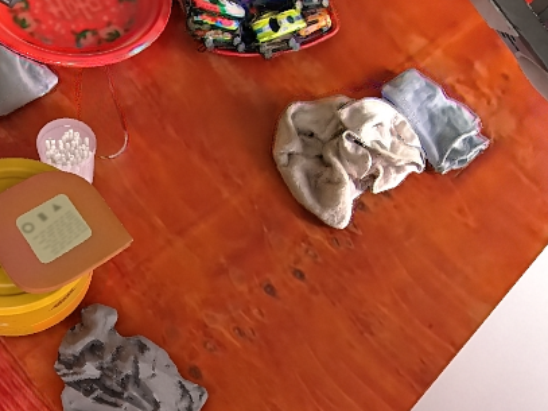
What's the depth to the labelled lid at <62, 213>? (in centimeters) Answer: Approx. 54.4 cm.
The point at <213, 398> and the beige cloth at <298, 139>: which of them is farther from the lens? Answer: The beige cloth at <298, 139>.
What depth does the camera see the blue gray cloth at <459, 143> at? (in centimeters) Answer: Approx. 81.4 cm.
Who's closer to the camera, the point at <22, 210> or the point at <458, 290>? Answer: The point at <22, 210>.
Could you check if the point at <296, 333> is closer to the camera than 36 cm? Yes or no? Answer: No.
